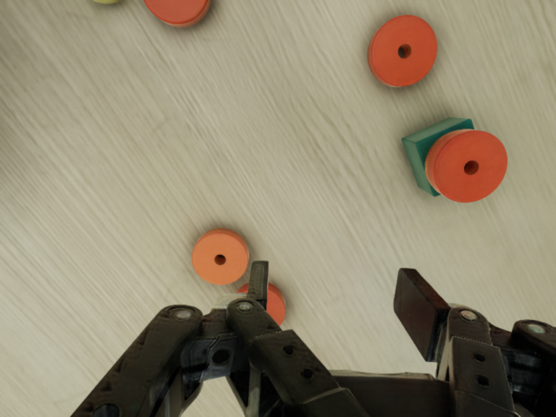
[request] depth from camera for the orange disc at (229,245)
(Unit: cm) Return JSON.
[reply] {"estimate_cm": 22.9}
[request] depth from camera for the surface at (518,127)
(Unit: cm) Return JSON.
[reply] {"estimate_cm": 22.1}
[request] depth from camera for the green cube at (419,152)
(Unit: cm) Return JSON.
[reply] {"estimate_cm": 20.0}
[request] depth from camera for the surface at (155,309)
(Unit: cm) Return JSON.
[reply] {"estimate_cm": 25.4}
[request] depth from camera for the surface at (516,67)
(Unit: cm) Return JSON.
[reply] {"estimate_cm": 21.2}
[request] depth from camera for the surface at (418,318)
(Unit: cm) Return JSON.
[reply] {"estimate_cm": 14.0}
